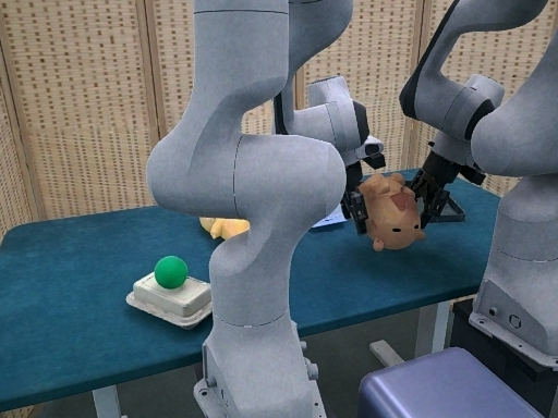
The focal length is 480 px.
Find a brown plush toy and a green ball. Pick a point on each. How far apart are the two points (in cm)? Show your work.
Brown plush toy: pixel (388, 209), depth: about 101.0 cm
Green ball: pixel (169, 268), depth: about 88.7 cm
Gap in the image plane: about 44.2 cm
Depth gap = 101.0 - 88.7 = 12.3 cm
Straight-line distance = sqrt(gap in the image plane^2 + depth gap^2) = sqrt(44.2^2 + 12.3^2) = 45.9 cm
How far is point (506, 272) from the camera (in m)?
0.827
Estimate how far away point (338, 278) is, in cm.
105.0
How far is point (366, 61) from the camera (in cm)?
180.0
